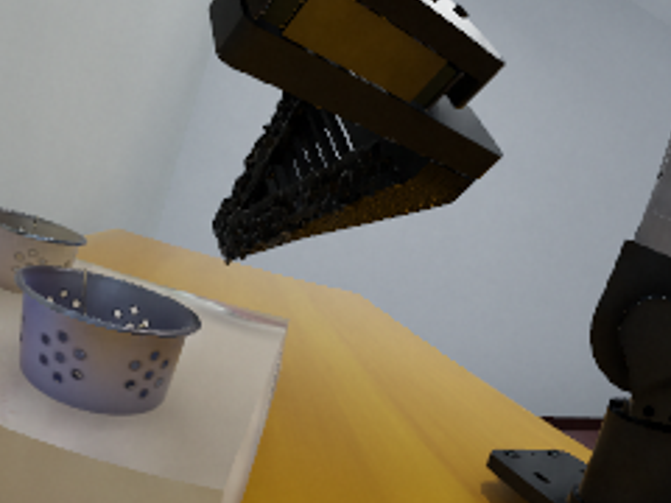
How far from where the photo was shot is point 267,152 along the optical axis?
0.487ft

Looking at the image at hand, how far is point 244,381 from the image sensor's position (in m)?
0.251

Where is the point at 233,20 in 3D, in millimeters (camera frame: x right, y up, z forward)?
(-16, 34, 71)

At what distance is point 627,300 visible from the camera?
218 millimetres

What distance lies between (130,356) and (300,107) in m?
0.098

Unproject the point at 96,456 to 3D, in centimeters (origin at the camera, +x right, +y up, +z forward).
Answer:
(-7.0, -6.3, 13.6)

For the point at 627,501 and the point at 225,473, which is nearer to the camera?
the point at 225,473

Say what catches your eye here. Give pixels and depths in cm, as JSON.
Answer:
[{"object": "off-white box", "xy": [71, 490], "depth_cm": 13.5}]

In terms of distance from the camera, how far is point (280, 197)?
140mm

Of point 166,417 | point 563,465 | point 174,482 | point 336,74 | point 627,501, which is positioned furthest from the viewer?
point 563,465

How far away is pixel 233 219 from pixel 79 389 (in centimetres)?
8.0

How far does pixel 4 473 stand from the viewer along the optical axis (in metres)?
0.131

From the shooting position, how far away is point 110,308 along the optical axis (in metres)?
0.216

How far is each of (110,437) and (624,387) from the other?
0.215m

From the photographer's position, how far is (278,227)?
0.451ft

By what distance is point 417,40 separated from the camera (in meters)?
0.080

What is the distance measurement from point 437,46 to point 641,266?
0.621 ft

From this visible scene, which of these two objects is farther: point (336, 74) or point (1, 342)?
point (1, 342)
